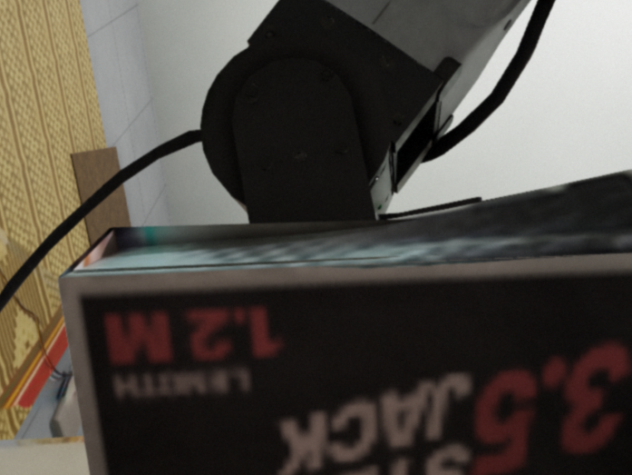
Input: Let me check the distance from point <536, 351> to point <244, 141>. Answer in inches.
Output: 6.0in
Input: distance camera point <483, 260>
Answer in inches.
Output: 3.6in
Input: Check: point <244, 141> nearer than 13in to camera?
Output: yes
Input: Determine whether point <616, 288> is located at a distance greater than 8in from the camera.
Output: no
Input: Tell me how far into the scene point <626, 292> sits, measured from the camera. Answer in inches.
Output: 3.6in
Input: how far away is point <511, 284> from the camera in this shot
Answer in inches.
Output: 3.6in
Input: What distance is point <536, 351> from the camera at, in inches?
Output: 3.7in
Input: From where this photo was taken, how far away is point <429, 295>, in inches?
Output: 3.6in
